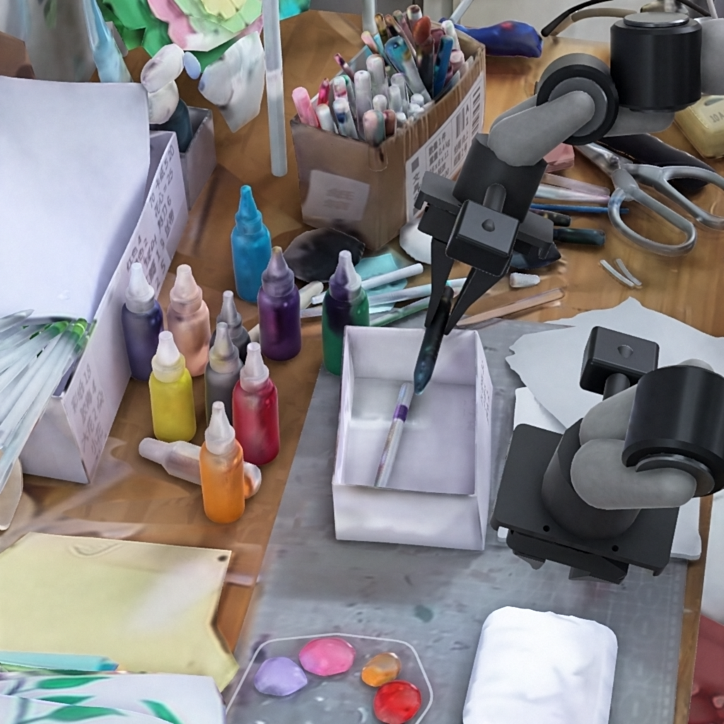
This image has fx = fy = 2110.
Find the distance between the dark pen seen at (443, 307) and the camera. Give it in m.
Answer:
1.57
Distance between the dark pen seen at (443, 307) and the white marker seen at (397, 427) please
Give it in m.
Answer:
0.10
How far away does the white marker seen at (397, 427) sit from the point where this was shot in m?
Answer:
1.58
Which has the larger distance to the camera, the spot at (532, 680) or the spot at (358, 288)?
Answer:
spot at (358, 288)
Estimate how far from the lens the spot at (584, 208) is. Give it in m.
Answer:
1.78
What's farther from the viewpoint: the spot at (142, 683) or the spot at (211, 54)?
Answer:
spot at (211, 54)
